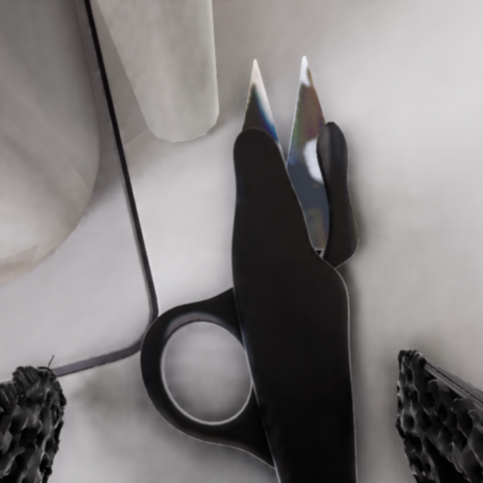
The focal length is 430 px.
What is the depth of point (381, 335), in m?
0.111
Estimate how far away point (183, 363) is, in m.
0.108
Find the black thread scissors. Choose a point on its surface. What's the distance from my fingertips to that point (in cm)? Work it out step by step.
Where the fingertips would meet: pixel (227, 381), depth: about 9.9 cm
Black thread scissors: pixel (270, 277), depth: about 10.1 cm
Forward = object depth - fingertip depth = 10.1 - 9.9 = 0.2 cm
Right of the fingertips: about 1.0 cm
Down from the fingertips: about -2.4 cm
Total distance = sqrt(forward^2 + right^2 + down^2) = sqrt(0.2^2 + 1.0^2 + (-2.4)^2) = 2.6 cm
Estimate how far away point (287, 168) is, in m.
0.112
